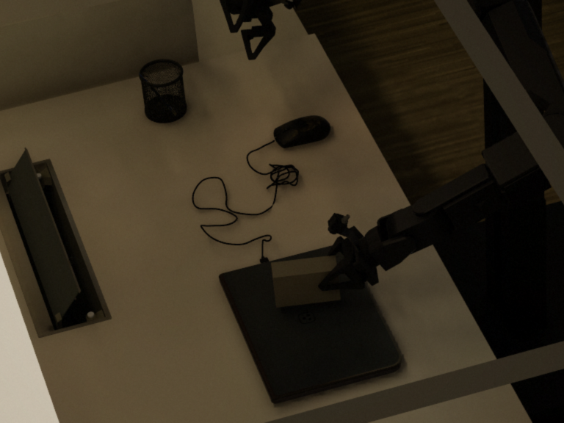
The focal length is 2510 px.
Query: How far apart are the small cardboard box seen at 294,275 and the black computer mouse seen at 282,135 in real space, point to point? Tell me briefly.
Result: Best guess: 1.8 ft.
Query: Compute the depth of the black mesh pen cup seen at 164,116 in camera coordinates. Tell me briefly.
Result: About 16.4 ft.
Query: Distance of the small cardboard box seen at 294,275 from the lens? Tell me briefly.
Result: Its depth is about 14.6 ft.
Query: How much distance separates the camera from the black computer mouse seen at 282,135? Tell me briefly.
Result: I'd estimate 16.1 ft.
